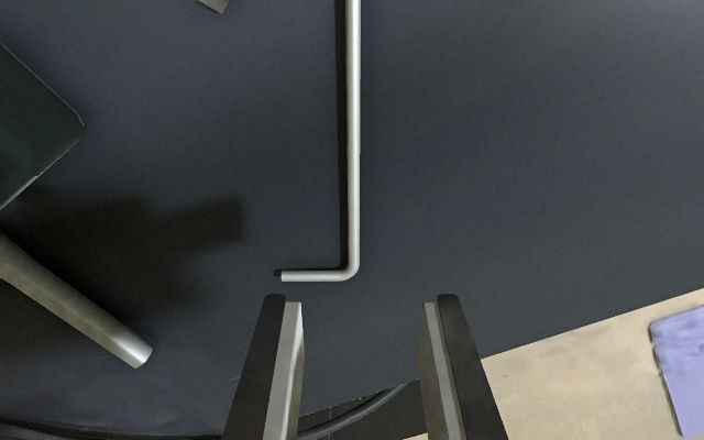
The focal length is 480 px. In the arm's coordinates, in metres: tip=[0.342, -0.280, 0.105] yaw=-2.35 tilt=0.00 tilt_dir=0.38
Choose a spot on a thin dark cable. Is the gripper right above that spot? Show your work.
Thin dark cable: pixel (370, 403)
Going straight down, the gripper lands at: (358, 179)
Offset right in the picture ≈ 0.007 m
Offset up in the picture ≈ -0.144 m
Picture right, in the arm's axes = (cos(yaw), sin(yaw)) = (cos(-2.35), sin(-2.35)) = (-0.703, -0.711)
Picture up, in the arm's axes = (-sin(yaw), cos(yaw)) = (0.711, -0.703)
Move = offset right × picture right + offset up × picture up = 0.007 × (-0.703, -0.711) + (-0.144) × (0.711, -0.703) = (-0.107, 0.096) m
Goal = tip + move = (0.342, -0.280) + (-0.107, 0.096) = (0.235, -0.184) m
Distance to move = √((-0.107)² + 0.096²) = 0.144 m
Lined up (within 0.02 m)? 0.144 ≥ 0.02, so no
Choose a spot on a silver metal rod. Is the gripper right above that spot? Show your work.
Silver metal rod: pixel (31, 279)
Going straight down, the gripper lands at: (358, 179)
Offset right in the picture ≈ -0.123 m
Offset up in the picture ≈ -0.040 m
Picture right, in the arm's axes = (cos(yaw), sin(yaw)) = (cos(-2.35), sin(-2.35)) = (-0.703, -0.711)
Picture up, in the arm's axes = (-sin(yaw), cos(yaw)) = (0.711, -0.703)
Move = offset right × picture right + offset up × picture up = -0.123 × (-0.703, -0.711) + (-0.040) × (0.711, -0.703) = (0.058, 0.116) m
Goal = tip + move = (0.342, -0.280) + (0.058, 0.116) = (0.400, -0.164) m
Distance to move = √(0.058² + 0.116²) = 0.130 m
Lined up (within 0.02 m)? 0.130 ≥ 0.02, so no
